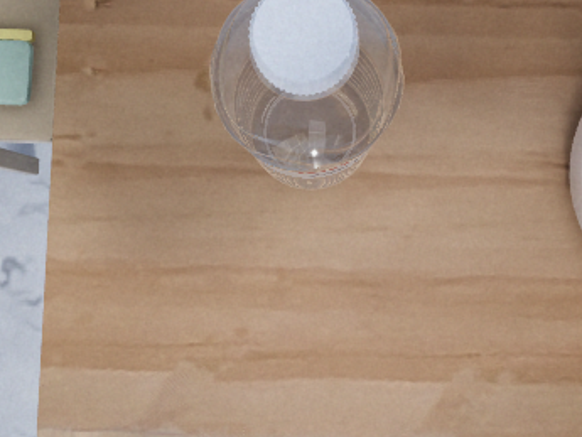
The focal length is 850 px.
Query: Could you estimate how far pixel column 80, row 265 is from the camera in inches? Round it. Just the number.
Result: 18
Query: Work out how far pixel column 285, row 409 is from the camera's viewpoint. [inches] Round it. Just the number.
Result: 18
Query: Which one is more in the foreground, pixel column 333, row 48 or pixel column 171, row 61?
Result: pixel column 333, row 48
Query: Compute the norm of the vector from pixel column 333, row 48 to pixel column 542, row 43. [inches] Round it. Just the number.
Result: 10
